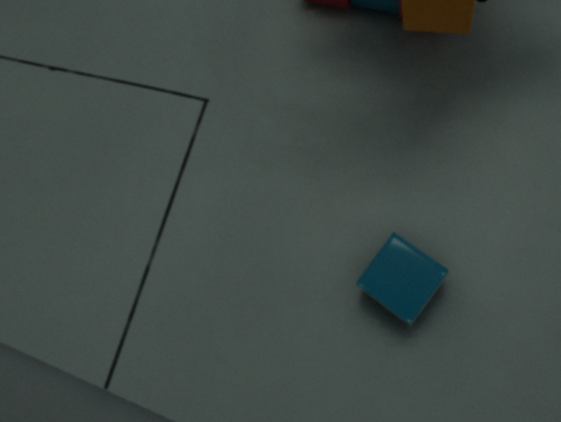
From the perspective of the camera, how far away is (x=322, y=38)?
42.5cm

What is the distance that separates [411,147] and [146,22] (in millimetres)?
249

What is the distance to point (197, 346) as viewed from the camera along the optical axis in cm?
39.4

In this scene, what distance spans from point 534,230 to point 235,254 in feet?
0.665

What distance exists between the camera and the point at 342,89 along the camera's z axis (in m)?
0.411

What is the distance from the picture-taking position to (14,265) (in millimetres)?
442

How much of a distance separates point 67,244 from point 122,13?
0.203m

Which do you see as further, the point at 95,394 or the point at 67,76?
the point at 67,76

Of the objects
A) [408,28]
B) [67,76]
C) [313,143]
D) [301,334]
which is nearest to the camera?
[408,28]

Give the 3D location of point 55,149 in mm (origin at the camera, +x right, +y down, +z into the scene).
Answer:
(-186, -51, 458)

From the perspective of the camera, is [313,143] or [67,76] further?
[67,76]

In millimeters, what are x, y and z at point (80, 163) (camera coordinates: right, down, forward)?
(-163, -39, 450)

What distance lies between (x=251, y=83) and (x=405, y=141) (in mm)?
129

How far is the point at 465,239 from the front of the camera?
367mm

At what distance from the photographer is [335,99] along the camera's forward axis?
411 millimetres

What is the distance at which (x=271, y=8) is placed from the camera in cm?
44.1

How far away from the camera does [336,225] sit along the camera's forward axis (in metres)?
0.390

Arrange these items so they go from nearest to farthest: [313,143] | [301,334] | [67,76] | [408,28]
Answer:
[408,28] < [301,334] < [313,143] < [67,76]

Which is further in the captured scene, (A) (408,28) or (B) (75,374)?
(B) (75,374)

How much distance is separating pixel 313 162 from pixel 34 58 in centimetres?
27.3

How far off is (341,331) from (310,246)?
61 millimetres

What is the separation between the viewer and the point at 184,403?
0.387 metres

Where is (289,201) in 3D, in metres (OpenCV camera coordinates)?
(0.007, -0.008, 0.402)
